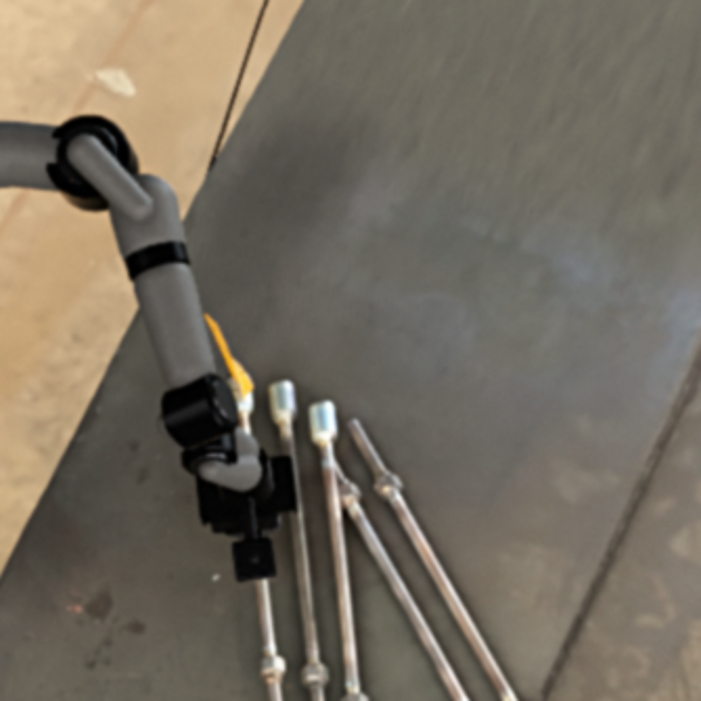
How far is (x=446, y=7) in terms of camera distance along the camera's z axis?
4.872 m

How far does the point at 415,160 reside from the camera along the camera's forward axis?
475.8 centimetres

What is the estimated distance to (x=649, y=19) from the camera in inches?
190.52

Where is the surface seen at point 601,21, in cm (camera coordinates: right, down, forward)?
(28.7, -37.5, 484.3)

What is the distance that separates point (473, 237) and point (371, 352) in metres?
0.185

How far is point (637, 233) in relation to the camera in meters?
4.680

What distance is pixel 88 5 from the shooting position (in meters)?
6.085

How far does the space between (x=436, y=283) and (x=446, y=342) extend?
0.078 meters

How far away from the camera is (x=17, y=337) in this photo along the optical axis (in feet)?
18.967

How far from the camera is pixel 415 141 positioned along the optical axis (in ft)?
15.656

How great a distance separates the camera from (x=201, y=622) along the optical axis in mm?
4454

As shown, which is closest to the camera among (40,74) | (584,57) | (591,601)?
(591,601)

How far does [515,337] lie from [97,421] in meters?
0.463

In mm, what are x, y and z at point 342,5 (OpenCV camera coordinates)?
(-10, -397, 4885)

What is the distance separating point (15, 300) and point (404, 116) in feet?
3.819

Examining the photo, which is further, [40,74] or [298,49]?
[40,74]

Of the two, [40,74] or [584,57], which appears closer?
[584,57]

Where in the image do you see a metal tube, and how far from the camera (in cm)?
[273,676], 436.1 cm
